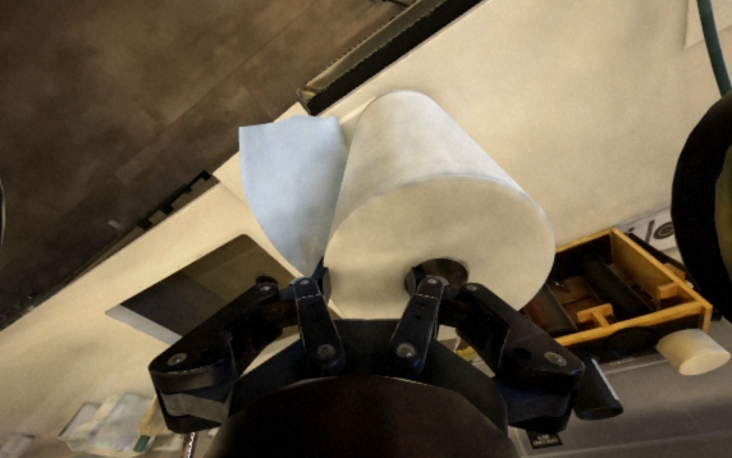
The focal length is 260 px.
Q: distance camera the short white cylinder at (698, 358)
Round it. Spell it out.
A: thirty-five centimetres
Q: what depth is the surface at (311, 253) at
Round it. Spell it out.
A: twenty-two centimetres
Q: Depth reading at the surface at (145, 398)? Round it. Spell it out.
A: one hundred one centimetres
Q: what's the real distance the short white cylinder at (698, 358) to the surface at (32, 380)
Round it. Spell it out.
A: one hundred eighty-one centimetres
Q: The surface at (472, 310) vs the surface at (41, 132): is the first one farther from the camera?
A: no
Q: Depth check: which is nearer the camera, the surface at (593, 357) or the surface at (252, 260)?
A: the surface at (593, 357)
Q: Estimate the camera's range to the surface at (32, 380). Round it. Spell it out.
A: ninety-three centimetres
